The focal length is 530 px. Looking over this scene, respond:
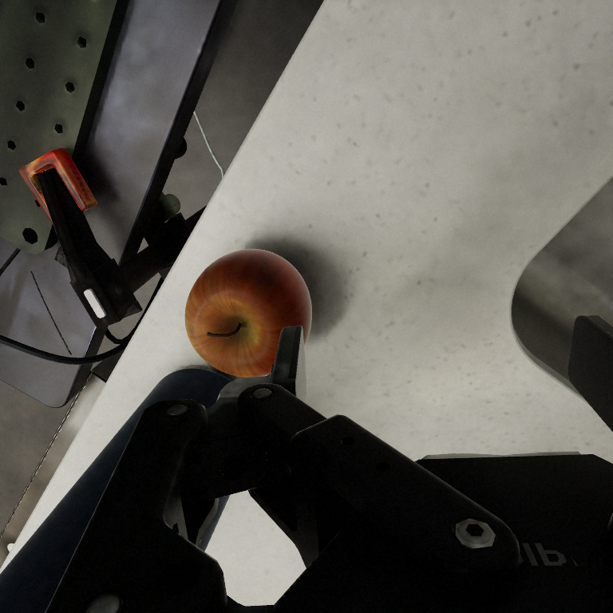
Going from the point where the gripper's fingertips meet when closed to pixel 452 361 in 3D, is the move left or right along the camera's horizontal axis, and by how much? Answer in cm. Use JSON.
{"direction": "right", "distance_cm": 4.0}

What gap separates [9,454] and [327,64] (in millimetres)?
1889

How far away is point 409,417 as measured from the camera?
0.312 meters

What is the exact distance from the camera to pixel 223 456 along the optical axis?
11.4cm

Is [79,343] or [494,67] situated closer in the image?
[494,67]

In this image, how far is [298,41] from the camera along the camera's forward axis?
1.043m

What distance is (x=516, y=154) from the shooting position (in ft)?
0.790

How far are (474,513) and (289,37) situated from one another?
112.1 cm

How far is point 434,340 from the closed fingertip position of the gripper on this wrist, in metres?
0.120

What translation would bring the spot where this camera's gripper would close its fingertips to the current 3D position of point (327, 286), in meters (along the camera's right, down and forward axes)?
(-0.029, -0.020, 0.116)

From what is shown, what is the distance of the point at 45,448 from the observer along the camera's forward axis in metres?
1.689

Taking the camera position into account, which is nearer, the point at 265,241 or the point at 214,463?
the point at 214,463

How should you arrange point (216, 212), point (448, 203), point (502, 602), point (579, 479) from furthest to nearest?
point (216, 212), point (448, 203), point (579, 479), point (502, 602)

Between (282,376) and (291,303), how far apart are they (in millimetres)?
117

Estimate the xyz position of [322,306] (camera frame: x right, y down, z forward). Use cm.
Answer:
(0.9, 0.0, 29.3)

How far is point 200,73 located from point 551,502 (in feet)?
0.948

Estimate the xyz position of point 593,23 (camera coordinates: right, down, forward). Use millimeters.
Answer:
(117, -115, 215)

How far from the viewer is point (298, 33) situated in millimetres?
1037

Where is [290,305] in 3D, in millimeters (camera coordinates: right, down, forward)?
(-8, -1, 244)

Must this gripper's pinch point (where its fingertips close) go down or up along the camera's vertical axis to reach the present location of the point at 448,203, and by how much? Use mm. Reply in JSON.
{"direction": "up", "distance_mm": 59}

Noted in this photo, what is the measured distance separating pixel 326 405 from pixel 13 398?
1.607 m

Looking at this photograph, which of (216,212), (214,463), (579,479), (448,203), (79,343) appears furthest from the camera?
(79,343)

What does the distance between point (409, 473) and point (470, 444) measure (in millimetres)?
247

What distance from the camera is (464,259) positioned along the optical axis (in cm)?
26.6

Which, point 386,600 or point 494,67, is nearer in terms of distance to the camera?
point 386,600

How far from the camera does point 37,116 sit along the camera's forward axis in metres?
0.307

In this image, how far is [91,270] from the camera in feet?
1.010
